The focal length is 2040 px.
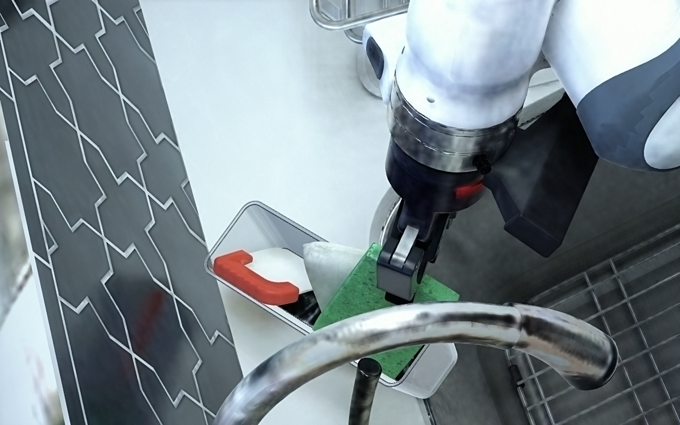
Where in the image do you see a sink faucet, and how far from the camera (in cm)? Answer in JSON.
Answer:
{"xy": [538, 338], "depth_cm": 122.7}

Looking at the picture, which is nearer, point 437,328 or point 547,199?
point 437,328

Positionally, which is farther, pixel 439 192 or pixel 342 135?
pixel 342 135

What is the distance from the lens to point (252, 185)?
1.76 metres

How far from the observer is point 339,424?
5.296 feet

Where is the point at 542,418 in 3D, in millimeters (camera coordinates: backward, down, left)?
(-1810, 183, -180)

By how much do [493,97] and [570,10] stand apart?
0.07m

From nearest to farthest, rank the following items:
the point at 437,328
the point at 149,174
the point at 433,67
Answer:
the point at 437,328, the point at 433,67, the point at 149,174

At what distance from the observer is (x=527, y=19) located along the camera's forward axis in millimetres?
1246

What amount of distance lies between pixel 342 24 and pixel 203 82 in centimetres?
25.0

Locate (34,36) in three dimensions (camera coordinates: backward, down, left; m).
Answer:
(-1.595, -0.137, 0.239)

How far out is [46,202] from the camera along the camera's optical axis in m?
1.45

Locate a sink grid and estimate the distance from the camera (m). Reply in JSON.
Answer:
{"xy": [518, 380], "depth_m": 1.813}

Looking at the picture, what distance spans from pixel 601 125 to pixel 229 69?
25.19 inches

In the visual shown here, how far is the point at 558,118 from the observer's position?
138.8 centimetres

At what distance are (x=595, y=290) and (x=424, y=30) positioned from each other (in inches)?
24.84

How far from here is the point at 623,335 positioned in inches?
71.48

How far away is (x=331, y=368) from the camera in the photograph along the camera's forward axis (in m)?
1.20

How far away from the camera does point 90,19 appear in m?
1.75
